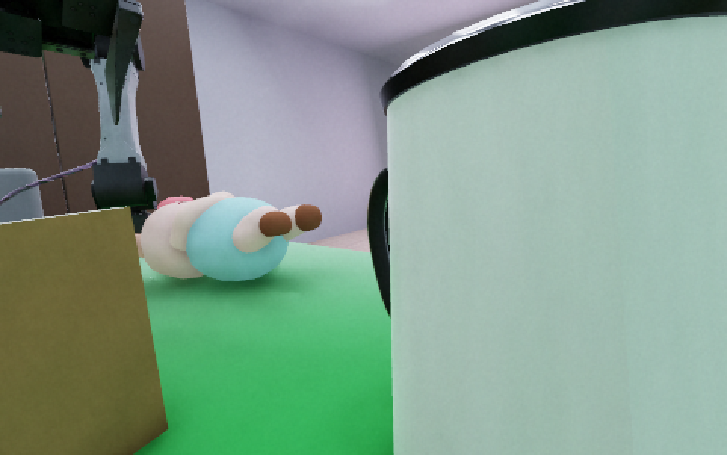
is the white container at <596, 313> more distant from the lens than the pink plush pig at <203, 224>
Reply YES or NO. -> NO
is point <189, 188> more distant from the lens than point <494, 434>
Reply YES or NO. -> YES
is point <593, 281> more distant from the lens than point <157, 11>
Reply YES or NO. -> NO
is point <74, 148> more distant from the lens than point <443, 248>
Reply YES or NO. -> YES
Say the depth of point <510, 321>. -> 5.9 cm
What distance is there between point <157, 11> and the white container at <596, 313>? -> 171.4 cm
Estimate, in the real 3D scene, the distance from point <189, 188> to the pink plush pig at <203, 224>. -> 121.1 cm
